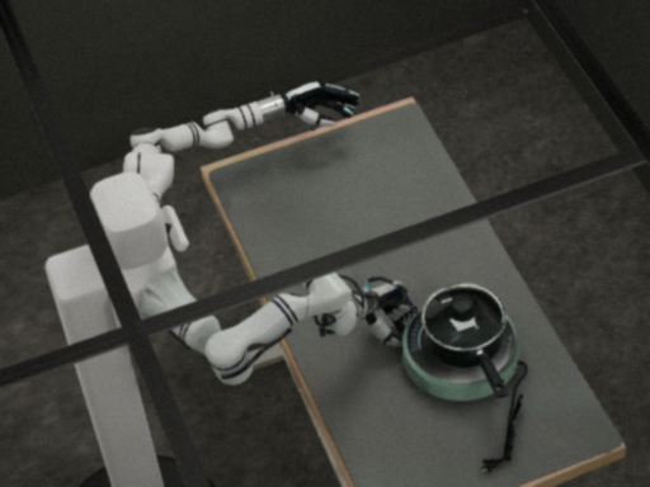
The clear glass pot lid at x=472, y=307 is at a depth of four hundred four centimetres.
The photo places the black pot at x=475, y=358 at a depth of four hundred three centimetres.
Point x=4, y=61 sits five hundred twenty-one centimetres from the camera.
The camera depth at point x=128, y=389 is four hundred two centimetres.
